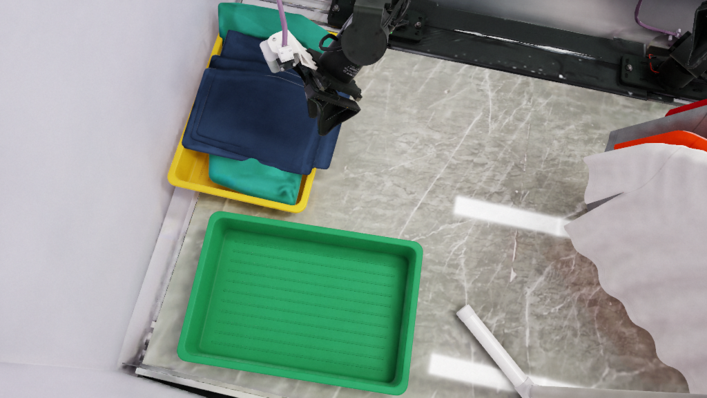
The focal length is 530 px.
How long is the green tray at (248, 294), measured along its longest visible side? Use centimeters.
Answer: 37.4 cm
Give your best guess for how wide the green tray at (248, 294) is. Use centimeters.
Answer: 25.2 cm
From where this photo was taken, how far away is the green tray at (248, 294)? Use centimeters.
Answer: 94.0 cm
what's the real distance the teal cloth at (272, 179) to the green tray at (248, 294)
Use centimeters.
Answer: 20.8 cm
